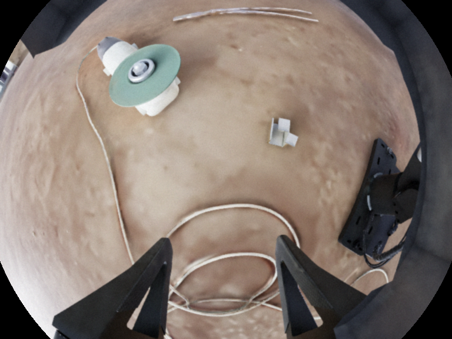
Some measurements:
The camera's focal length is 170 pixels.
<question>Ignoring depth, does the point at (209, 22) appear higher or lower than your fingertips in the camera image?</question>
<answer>higher</answer>
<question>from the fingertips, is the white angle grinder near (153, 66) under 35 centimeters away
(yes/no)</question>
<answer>yes</answer>
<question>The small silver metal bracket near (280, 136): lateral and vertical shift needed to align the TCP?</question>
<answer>right: 8.1 centimeters and up: 2.2 centimeters</answer>
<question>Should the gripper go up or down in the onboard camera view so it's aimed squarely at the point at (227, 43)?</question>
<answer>up</answer>
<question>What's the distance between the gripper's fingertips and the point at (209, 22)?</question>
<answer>39.8 centimeters</answer>
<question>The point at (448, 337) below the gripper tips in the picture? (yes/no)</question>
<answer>yes</answer>
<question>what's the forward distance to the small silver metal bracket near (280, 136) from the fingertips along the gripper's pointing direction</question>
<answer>15.4 centimeters</answer>
